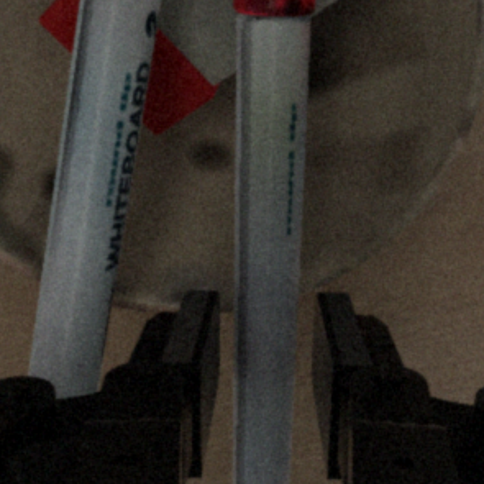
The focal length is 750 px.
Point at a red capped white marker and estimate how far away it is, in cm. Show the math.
Pixel: (268, 164)
Endpoints: (234, 261), (299, 264)
Size in pixels = √((299 - 234)² + (264 - 261)²) = 65 px
True size ≈ 1.3 cm
Depth = focal length × true size / size in pixels = 750 × 1.3 / 65 = 15.0 cm
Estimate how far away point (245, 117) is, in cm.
13.9
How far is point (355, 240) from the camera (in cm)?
16.3
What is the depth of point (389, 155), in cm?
16.7
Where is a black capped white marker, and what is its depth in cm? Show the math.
Pixel: (97, 191)
Endpoints: (57, 168), (132, 179)
Size in pixels = √((132 - 57)² + (179 - 168)²) = 76 px
True size ≈ 1.4 cm
Depth = focal length × true size / size in pixels = 750 × 1.4 / 76 = 13.8 cm
